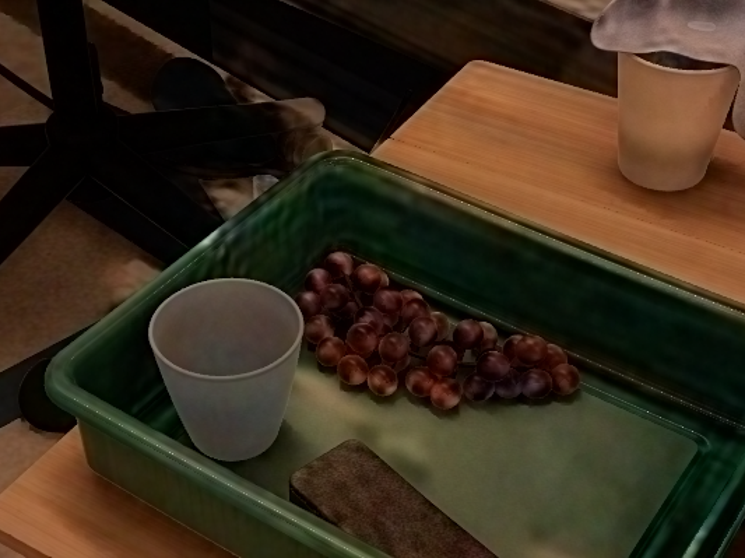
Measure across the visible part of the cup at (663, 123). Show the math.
Real size: about 7.1 cm
Opposite edges: (617, 118), (721, 131)
Size in the image = sqrt((721 - 617)^2 + (131 - 118)^2) = 105 px
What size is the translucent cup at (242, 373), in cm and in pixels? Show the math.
Real size: about 9.9 cm
Opposite edges: (208, 281), (269, 446)
Size in the image = sqrt((269 - 208)^2 + (446 - 281)^2) = 176 px
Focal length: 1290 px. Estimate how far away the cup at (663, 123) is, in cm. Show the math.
Distance = focal length * real size / size in the image = 1290 * 7.1 / 105 = 87.2 cm
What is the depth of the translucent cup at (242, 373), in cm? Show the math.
Distance = focal length * real size / size in the image = 1290 * 9.9 / 176 = 72.6 cm
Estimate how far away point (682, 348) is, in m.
0.744
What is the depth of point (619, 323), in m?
0.763
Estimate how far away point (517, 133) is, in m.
1.000
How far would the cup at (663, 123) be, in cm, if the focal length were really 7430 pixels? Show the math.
Distance = focal length * real size / size in the image = 7430 * 7.1 / 105 = 502.4 cm
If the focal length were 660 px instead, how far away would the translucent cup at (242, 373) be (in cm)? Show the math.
Distance = focal length * real size / size in the image = 660 * 9.9 / 176 = 37.1 cm
